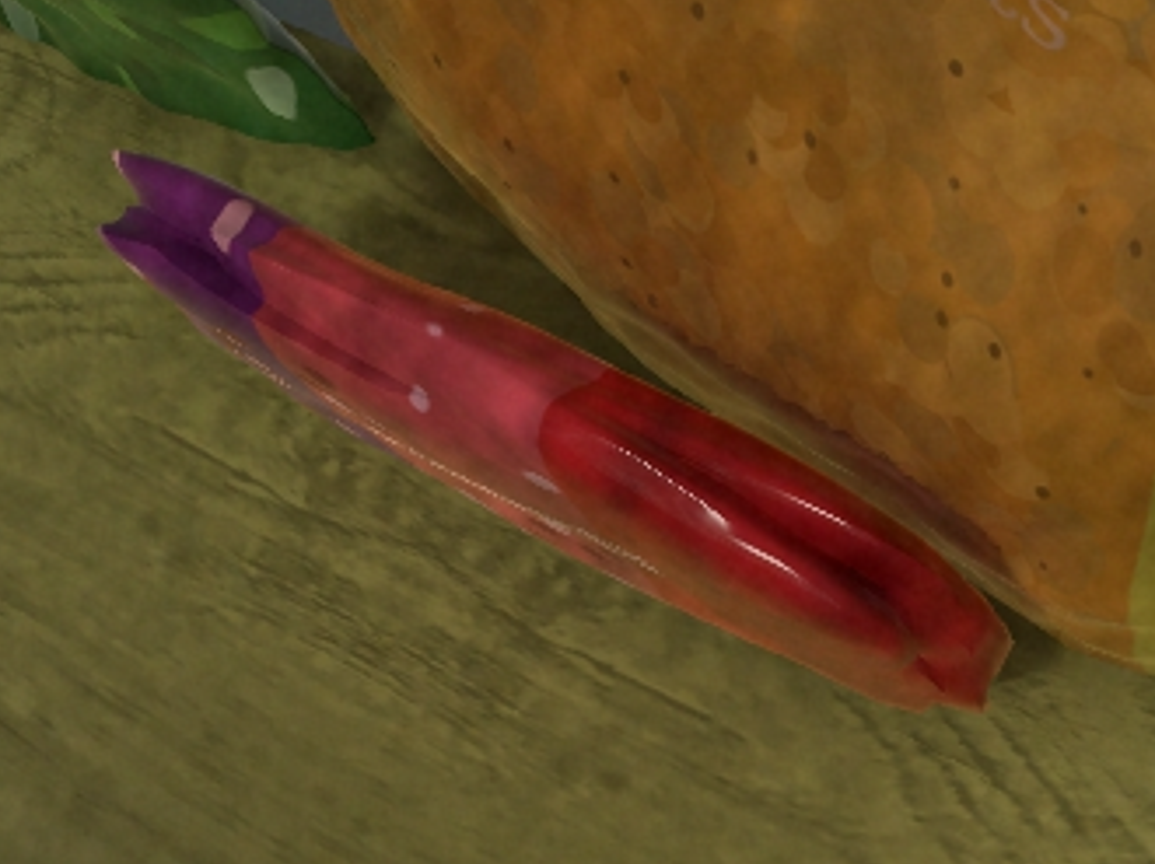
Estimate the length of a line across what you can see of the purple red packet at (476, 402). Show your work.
Physical span ≈ 15.2 cm
Edge pixels: (112, 220), (1000, 664)
Span in pixels = √((1000 - 112)² + (664 - 220)²) = 993 px
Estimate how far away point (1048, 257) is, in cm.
27.5
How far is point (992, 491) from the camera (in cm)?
30.8
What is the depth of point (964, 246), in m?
0.283
